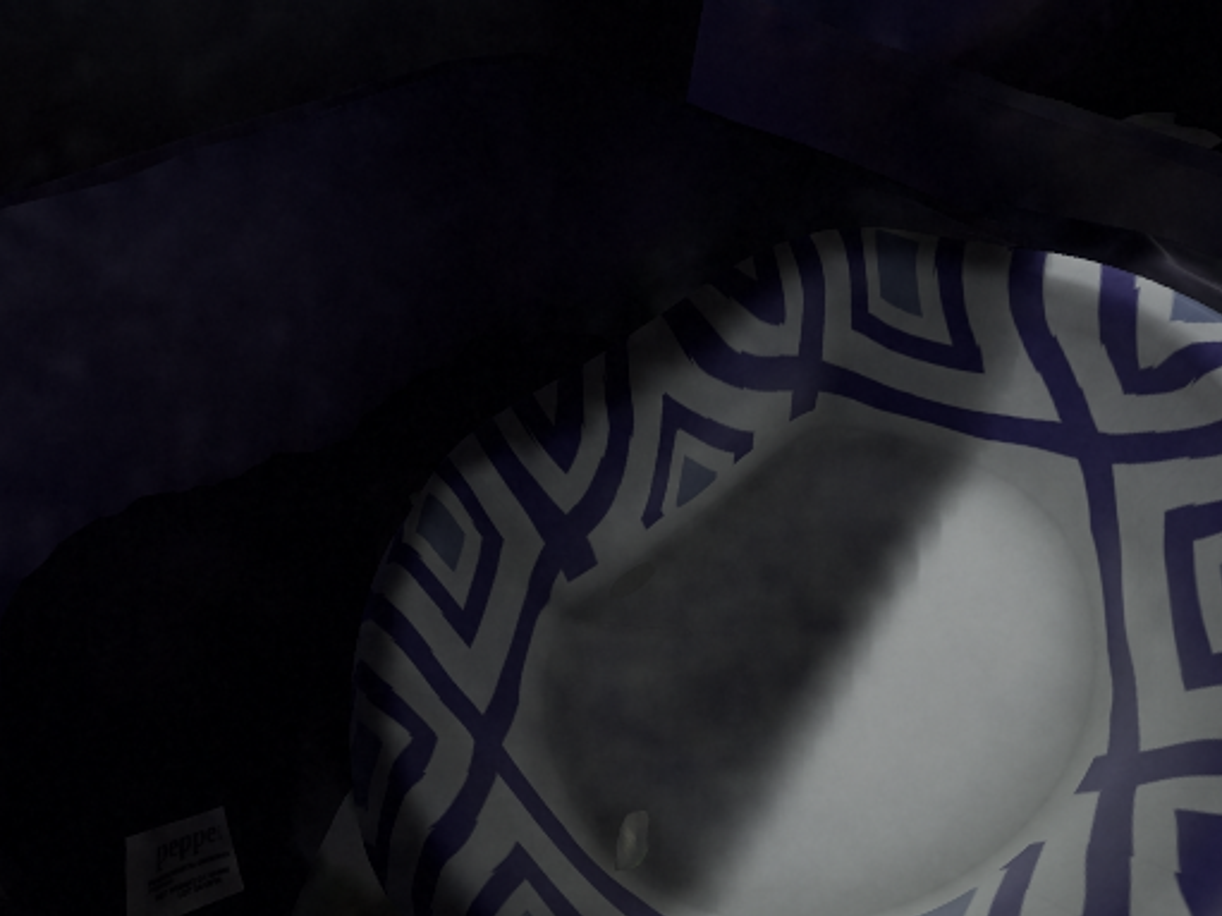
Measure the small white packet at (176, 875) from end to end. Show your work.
Actual size ≈ 2.6 cm
Opposite edges: (160, 826), (188, 912)
Size in pixels = sqrt((188 - 160)^2 + (912 - 826)^2) = 90 px
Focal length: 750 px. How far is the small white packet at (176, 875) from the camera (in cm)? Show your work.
Depth = focal length * actual size / size in pixels = 750 * 2.6 / 90 = 21.7 cm
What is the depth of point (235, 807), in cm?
22.3
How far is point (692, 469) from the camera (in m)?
0.161
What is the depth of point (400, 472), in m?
0.328
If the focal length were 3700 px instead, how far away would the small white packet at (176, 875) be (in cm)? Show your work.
Depth = focal length * actual size / size in pixels = 3700 * 2.6 / 90 = 106.9 cm
